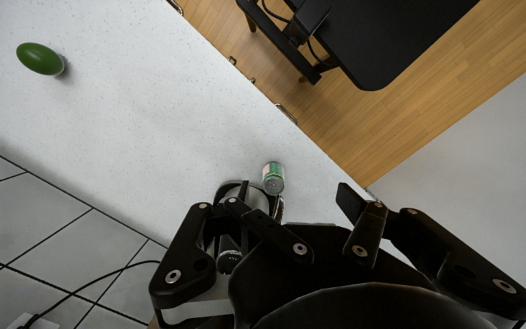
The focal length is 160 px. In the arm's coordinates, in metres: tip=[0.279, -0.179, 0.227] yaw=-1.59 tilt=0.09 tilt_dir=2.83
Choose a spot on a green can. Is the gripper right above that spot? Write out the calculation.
Green can: at (270, 172)
Spot straight below the gripper: (279, 129)
Offset right in the image: about -0.016 m
Offset up in the image: about -0.088 m
Image right, in the arm's axes = (cos(yaw), sin(yaw)) = (cos(-1.59), sin(-1.59)) = (-0.019, -1.000)
Image up, in the arm's axes = (-sin(yaw), cos(yaw)) = (1.000, -0.019)
Move = offset right * image right + offset up * image up = -0.016 * (-0.019, -1.000) + (-0.088) * (1.000, -0.019) = (-0.088, 0.018) m
New position = tip + move = (0.279, -0.179) + (-0.088, 0.018) = (0.191, -0.161) m
Length of the move = sqrt((-0.088)^2 + 0.018^2) = 0.090 m
Lined up (within 0.02 m)? 0.090 >= 0.02, so no
